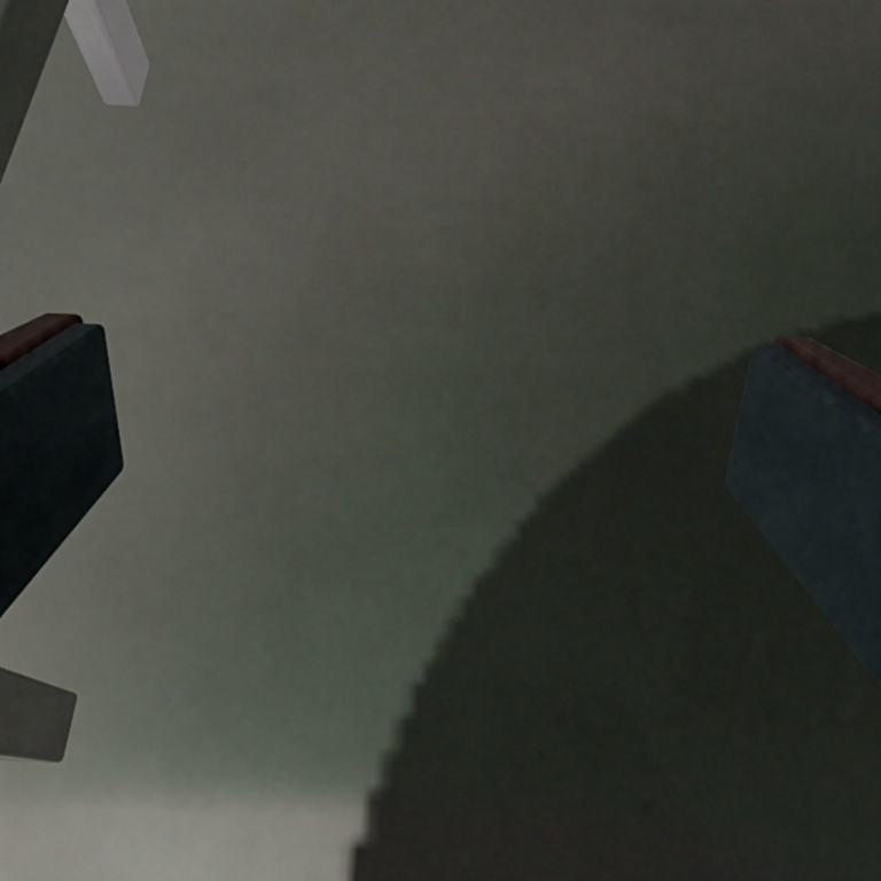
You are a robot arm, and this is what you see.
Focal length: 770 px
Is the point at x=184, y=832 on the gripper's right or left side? Left.
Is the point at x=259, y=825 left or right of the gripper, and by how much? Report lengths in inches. Left: 4.0 in.
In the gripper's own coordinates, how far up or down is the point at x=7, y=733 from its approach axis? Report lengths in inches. Down: 10.2 in.
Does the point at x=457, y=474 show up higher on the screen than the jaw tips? No.
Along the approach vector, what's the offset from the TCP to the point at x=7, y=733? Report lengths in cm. 19.8 cm.
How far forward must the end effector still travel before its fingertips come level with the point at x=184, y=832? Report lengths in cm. 21.5 cm.
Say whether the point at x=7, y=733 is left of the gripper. Yes.
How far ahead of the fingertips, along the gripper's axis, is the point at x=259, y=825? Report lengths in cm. 21.8 cm.
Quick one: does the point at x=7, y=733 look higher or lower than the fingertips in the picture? Lower.
